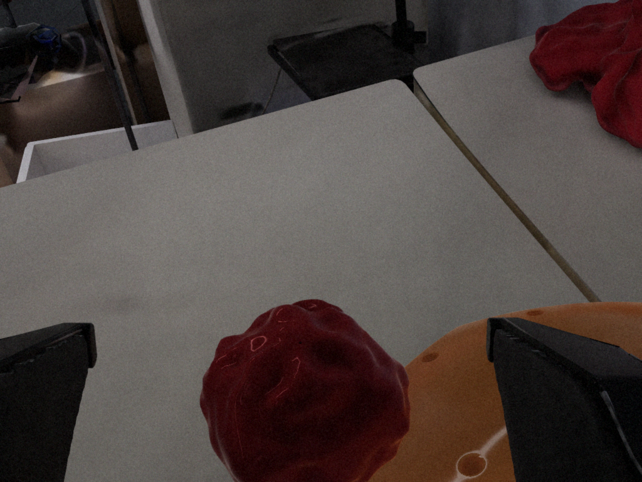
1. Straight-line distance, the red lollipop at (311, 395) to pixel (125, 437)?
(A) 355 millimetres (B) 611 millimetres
(A)
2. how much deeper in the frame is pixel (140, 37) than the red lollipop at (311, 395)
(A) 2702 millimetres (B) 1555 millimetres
(B)
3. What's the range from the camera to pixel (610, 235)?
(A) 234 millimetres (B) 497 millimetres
(B)
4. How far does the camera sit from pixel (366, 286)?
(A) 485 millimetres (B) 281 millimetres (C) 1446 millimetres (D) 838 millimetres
(A)
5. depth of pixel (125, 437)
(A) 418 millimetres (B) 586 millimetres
(A)
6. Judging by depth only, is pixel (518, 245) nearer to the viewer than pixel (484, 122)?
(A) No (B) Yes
(B)
